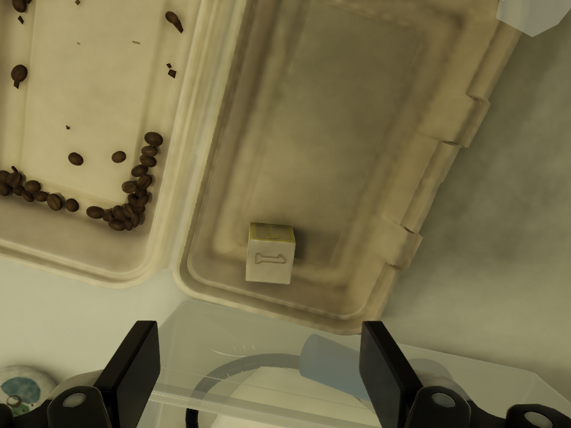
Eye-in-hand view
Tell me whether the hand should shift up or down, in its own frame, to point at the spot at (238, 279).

down

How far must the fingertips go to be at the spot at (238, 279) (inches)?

4.5

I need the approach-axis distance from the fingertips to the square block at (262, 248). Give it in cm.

8.9

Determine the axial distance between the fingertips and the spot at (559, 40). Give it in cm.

11.3

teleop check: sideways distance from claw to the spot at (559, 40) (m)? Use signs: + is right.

0.183

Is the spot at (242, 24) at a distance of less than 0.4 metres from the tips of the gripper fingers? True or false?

True

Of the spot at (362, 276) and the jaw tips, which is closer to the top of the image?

The spot at (362, 276)

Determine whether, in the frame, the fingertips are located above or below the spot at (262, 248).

Below

